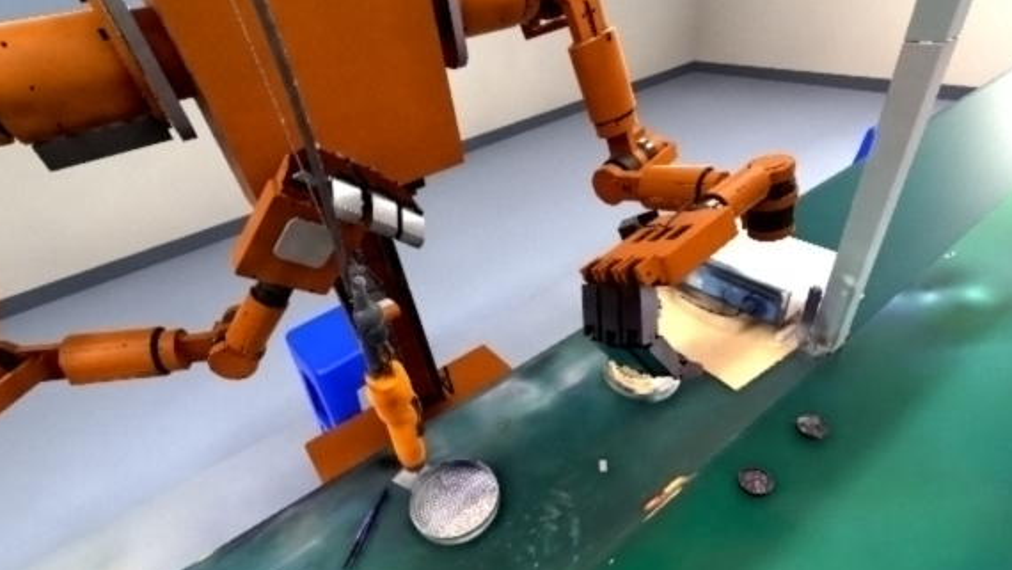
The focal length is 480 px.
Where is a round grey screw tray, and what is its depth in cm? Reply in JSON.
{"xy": [453, 475], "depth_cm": 65.3}
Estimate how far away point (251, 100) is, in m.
0.552
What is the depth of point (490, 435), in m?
0.707
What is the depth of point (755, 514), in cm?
57.1
